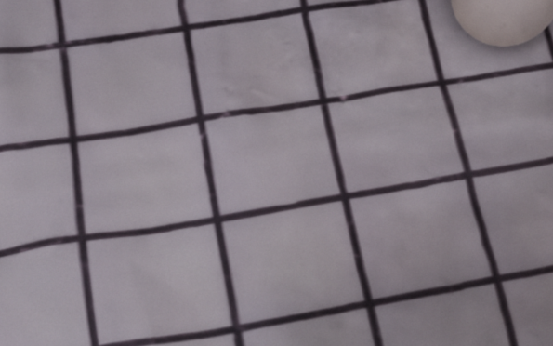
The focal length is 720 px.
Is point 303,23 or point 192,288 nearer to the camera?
point 192,288

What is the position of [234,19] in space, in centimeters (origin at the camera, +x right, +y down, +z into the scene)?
(-1.7, -6.1, 28.4)

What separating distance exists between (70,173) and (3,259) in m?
0.038

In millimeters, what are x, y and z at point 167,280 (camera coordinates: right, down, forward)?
(-39, 38, 256)

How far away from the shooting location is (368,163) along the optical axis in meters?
0.269

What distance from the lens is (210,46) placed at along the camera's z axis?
11.03 inches

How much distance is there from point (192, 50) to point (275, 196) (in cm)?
6.7

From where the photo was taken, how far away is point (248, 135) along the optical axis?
270mm

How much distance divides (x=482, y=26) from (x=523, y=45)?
35mm

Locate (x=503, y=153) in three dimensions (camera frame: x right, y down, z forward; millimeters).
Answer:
(86, -8, 272)

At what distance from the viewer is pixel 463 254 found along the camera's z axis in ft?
0.857

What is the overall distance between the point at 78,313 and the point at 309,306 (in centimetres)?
8.0

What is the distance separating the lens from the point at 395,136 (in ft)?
0.891

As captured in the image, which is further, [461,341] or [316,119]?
[316,119]

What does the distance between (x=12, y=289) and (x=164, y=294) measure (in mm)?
53

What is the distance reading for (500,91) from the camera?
0.918ft

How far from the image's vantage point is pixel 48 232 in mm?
257

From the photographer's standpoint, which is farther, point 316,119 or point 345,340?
point 316,119

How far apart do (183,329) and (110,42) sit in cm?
11.4

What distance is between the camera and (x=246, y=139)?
0.885 feet

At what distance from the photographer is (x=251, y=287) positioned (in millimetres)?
255
